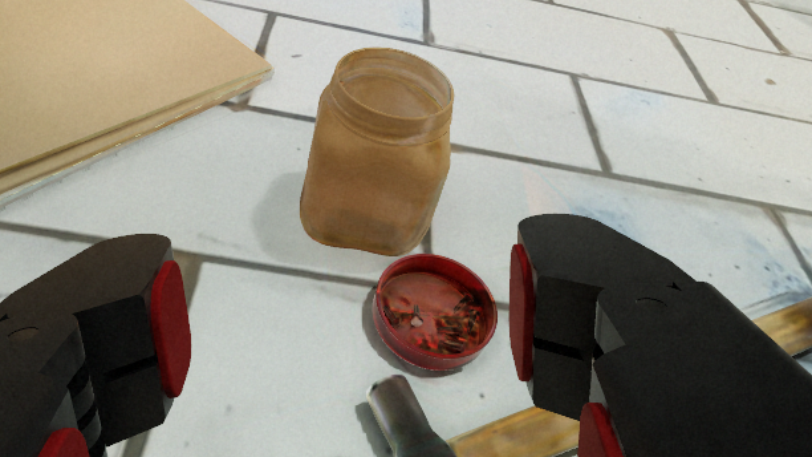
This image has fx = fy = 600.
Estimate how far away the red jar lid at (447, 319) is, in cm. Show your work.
True span ≈ 6.3 cm
Opposite edges: (377, 284), (489, 340)
Span in pixels = √((489 − 377)² + (340 − 284)²) = 125 px
Distance from the camera = focal length × true span ÷ span in pixels = 600 × 6.3 ÷ 125 = 30.2 cm
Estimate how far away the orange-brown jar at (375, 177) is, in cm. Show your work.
True span ≈ 10.9 cm
Opposite edges: (362, 251), (400, 50)
Span in pixels = √((400 − 362)² + (251 − 50)²) = 205 px
Distance from the camera = focal length × true span ÷ span in pixels = 600 × 10.9 ÷ 205 = 31.9 cm
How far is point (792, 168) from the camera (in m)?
0.487
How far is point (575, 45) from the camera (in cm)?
56.4
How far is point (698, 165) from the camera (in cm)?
46.4
